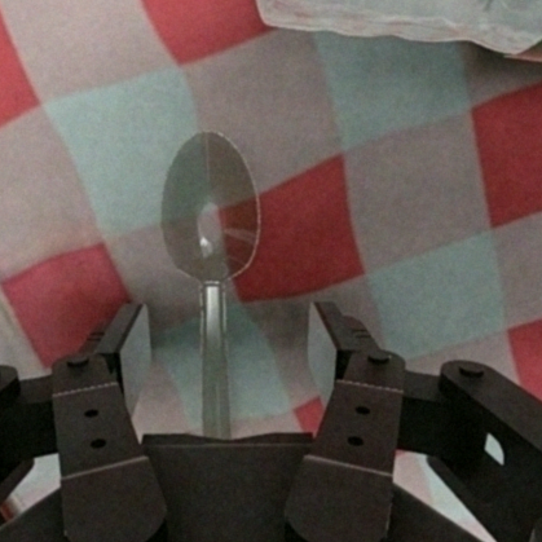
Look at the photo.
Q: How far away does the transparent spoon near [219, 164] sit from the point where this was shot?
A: 14.9 cm
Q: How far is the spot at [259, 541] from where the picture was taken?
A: 6.2 cm
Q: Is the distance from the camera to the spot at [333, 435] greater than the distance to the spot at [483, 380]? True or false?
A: false
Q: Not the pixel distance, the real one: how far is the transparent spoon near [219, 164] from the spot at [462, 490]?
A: 10.6 cm
